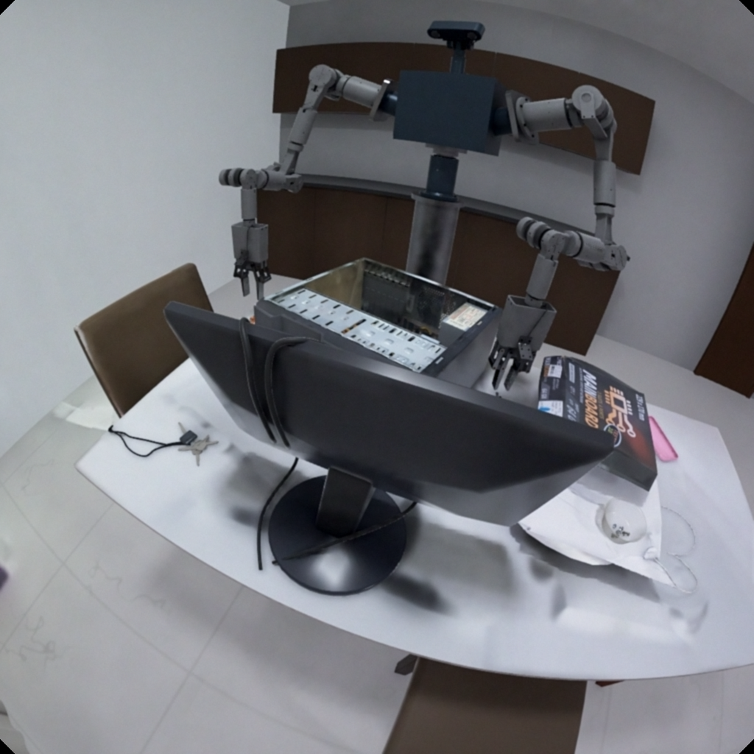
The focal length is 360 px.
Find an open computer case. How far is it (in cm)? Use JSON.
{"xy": [469, 344], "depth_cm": 66.3}
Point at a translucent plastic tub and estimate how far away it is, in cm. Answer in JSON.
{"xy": [624, 507], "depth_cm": 51.9}
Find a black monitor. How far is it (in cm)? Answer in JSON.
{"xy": [393, 418], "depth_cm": 30.6}
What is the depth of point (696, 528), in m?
0.533
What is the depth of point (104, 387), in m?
0.730
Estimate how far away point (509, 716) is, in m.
0.472
